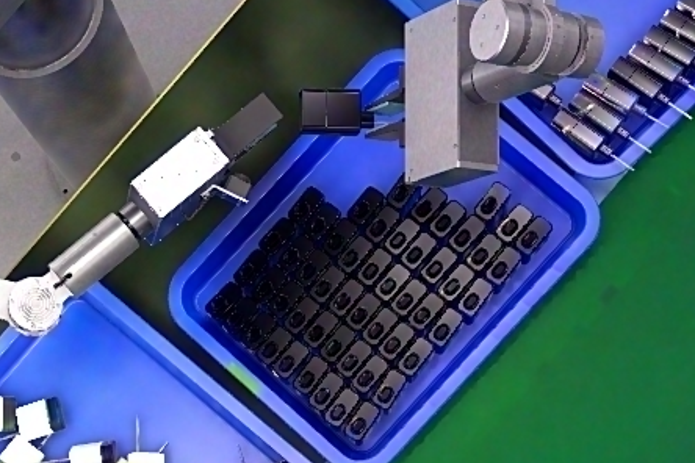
How long is the black rectangular case at (343, 104) at its longest point? In m, please. Return JSON.
Answer:
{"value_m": 0.07}
Give me the depth of the black rectangular case at (343, 104). In m, please. Return JSON.
Answer:
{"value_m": 1.63}
What would you say the width of the black rectangular case at (343, 104) is? In m, please. Return JSON.
Answer:
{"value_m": 0.05}
